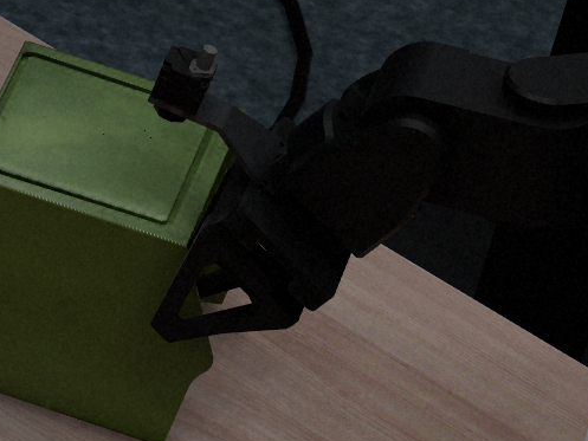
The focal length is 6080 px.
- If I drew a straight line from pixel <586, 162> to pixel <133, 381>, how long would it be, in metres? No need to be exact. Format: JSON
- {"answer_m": 0.3}
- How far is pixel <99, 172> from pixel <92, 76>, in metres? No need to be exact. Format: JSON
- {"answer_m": 0.1}
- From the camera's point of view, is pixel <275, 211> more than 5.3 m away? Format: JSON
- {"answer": false}
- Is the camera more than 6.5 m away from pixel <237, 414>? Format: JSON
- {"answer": false}
